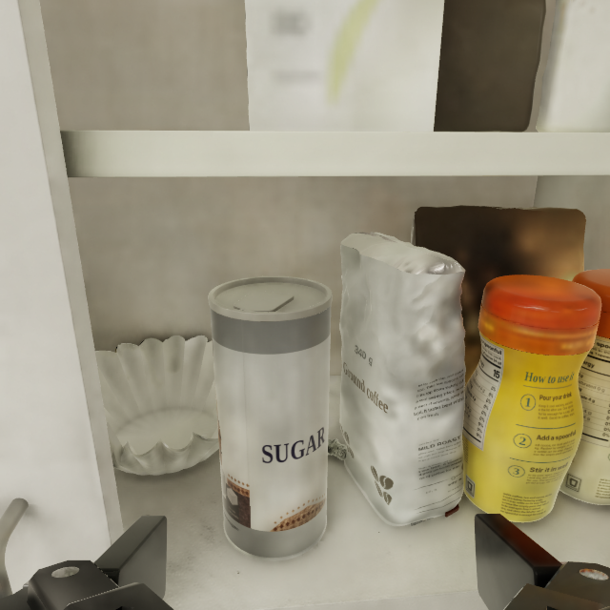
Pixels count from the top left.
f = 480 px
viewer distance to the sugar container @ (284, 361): 10.9 inches
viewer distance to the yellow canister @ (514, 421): 12.8 inches
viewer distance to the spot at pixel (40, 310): 7.7 inches
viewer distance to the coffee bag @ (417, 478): 13.7 inches
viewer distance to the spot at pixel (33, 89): 6.6 inches
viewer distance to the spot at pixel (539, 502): 13.6 inches
